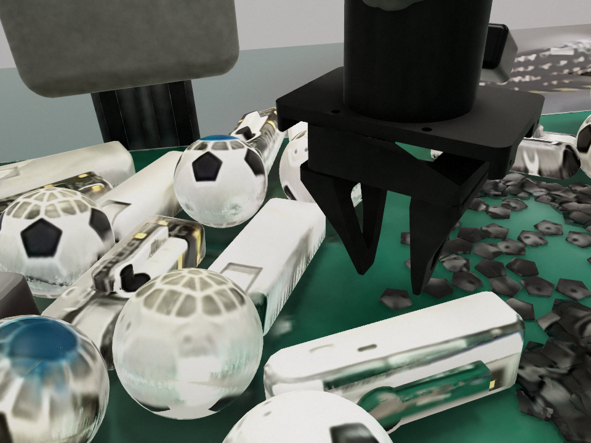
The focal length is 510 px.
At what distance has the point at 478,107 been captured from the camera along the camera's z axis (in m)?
0.209

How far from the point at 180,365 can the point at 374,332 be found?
7.8 cm

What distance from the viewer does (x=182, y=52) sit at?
0.390m

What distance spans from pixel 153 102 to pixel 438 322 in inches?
16.40

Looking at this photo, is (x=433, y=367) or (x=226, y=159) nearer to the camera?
(x=433, y=367)

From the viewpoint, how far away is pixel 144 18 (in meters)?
0.371

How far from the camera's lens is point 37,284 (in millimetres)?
270

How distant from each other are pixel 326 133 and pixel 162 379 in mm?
118

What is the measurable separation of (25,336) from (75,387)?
0.086 ft

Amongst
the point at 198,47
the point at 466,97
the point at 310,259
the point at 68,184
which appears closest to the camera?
the point at 466,97

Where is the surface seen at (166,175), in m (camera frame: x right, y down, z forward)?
(-0.094, -0.033, 0.370)

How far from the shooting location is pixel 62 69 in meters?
0.371

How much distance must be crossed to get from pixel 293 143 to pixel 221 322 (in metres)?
0.167

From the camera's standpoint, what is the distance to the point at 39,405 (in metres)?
0.176

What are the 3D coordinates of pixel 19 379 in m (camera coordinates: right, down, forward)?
(-0.095, 0.055, 0.175)

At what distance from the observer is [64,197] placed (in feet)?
0.911

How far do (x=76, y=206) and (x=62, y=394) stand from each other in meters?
0.124

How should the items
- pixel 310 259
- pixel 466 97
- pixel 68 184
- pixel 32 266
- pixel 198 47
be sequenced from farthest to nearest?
pixel 198 47, pixel 68 184, pixel 310 259, pixel 32 266, pixel 466 97

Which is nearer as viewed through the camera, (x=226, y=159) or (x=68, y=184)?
(x=226, y=159)

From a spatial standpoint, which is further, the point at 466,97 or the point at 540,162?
the point at 540,162

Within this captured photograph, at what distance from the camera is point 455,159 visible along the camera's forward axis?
0.220 metres

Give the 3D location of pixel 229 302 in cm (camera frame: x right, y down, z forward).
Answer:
(-2.7, 3.3, 20.6)

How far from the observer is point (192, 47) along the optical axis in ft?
1.281
